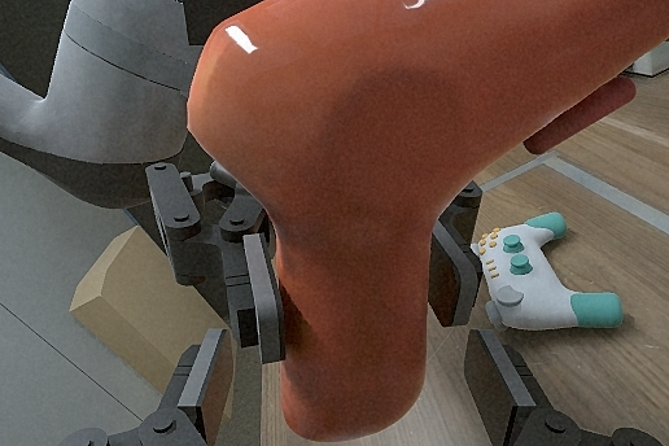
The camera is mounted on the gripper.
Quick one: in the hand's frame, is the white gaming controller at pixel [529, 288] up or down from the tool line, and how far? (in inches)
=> 4.0 inches down
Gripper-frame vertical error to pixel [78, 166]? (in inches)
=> 0.9 inches up
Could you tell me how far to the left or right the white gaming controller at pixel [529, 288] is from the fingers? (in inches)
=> 6.9 inches right
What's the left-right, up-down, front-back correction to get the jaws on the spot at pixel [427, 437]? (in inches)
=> 3.1 inches right; 8.3 inches down; 5.2 inches forward
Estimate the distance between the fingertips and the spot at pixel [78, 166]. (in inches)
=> ~9.3 inches
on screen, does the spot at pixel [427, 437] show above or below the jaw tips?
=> below
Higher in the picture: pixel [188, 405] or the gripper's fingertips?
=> the gripper's fingertips
